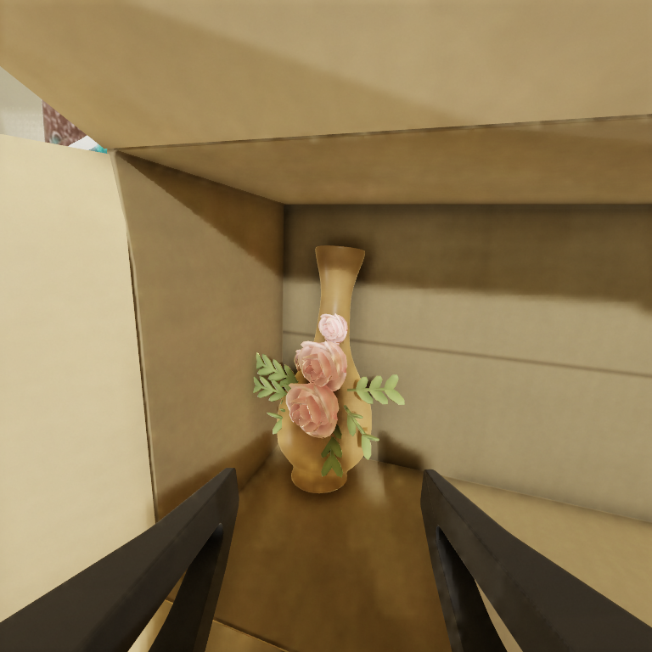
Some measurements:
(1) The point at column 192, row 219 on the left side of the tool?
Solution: Yes
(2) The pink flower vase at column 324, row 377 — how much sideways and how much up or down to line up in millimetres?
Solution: Left 2 mm; up 14 mm
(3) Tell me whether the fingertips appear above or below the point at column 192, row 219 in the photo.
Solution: Below
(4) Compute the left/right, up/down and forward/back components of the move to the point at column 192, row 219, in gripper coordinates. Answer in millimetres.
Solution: Left 47 mm; up 77 mm; forward 36 mm
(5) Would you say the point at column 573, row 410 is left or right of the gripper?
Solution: Right
